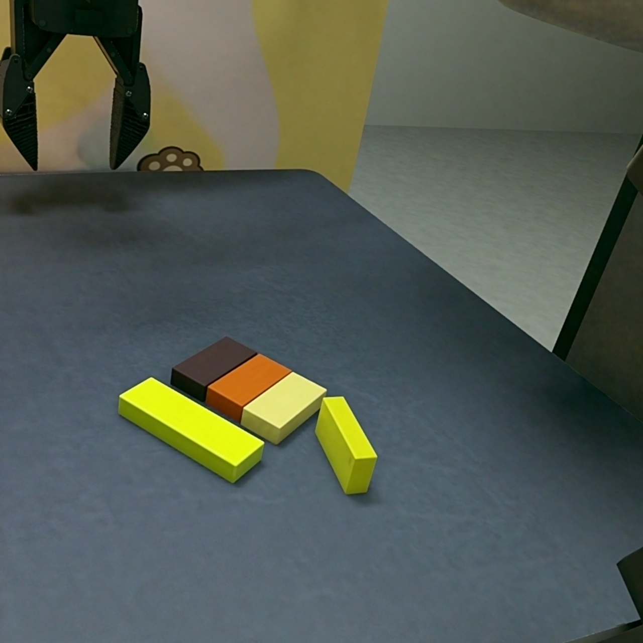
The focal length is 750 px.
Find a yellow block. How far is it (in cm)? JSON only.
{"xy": [354, 456], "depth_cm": 42.8}
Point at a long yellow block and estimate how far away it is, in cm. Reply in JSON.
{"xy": [183, 426], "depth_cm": 44.3}
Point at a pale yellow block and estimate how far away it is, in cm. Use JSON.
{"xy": [285, 414], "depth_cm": 47.3}
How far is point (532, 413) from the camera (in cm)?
55.4
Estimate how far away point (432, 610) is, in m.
0.380
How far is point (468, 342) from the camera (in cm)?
62.8
